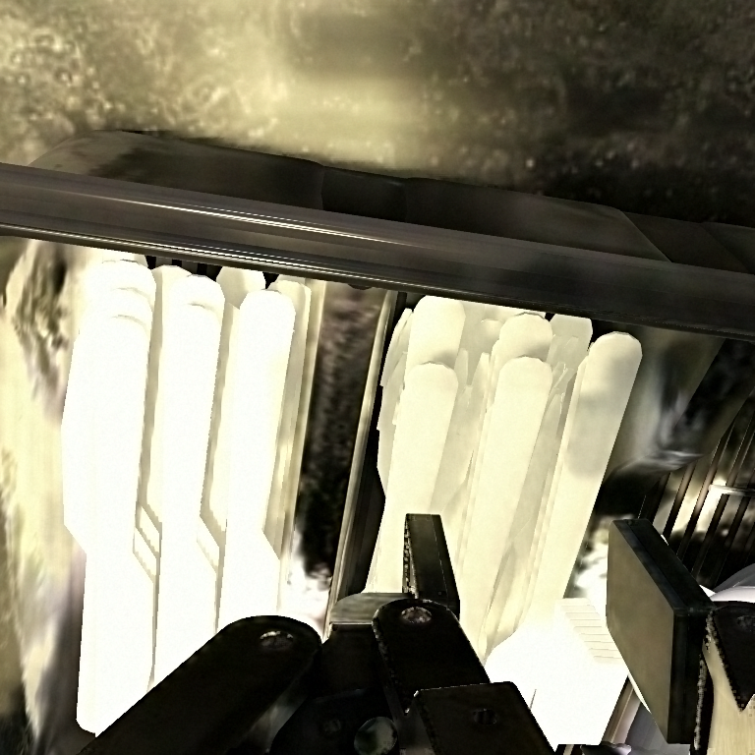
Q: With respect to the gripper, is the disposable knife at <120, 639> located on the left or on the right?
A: Left.
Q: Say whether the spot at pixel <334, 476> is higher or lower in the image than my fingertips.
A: Higher.
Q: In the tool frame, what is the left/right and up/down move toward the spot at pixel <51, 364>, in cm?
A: Left: 11.3 cm, then up: 2.3 cm.
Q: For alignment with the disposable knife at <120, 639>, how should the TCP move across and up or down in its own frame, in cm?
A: Left: 10.0 cm, then down: 5.7 cm.
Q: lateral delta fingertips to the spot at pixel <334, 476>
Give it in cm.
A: Left: 3.8 cm.
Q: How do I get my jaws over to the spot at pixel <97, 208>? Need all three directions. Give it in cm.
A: Left: 7.7 cm, then up: 6.6 cm, then forward: 0.7 cm.
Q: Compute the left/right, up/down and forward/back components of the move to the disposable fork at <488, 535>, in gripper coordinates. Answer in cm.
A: Right: 0.1 cm, then down: 1.7 cm, then forward: 5.4 cm.
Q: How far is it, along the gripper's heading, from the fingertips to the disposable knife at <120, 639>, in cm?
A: Approx. 7.2 cm.
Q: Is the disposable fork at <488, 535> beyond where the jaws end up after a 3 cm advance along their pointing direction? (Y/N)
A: Y.
